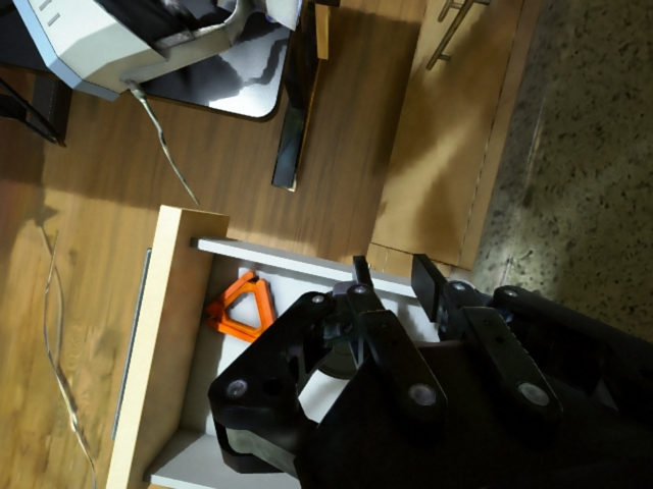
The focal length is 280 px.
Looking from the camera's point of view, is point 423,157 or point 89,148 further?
point 89,148

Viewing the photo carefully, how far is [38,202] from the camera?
3.465 ft

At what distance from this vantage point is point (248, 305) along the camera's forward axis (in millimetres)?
334

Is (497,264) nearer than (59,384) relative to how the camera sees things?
Yes

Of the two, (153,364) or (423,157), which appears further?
(423,157)

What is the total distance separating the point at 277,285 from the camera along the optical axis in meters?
0.33

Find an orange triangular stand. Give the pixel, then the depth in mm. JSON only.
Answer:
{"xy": [222, 321], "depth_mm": 324}

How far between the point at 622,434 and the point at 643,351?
34 millimetres

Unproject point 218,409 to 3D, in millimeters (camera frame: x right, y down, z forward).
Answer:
(-27, 42, 72)

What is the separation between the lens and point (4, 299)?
3.527 ft

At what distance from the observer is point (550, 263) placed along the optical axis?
199mm

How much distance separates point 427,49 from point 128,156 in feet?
3.48

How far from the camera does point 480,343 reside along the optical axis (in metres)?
0.08

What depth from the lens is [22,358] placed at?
108.6cm

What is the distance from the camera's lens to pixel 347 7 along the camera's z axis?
1015 mm

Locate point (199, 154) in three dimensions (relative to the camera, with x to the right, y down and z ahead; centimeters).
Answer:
(-46.9, -33.3, 104.4)

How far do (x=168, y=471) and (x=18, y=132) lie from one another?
1392 mm

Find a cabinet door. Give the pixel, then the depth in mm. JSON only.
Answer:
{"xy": [424, 223], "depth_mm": 449}

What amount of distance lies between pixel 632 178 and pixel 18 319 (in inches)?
65.97
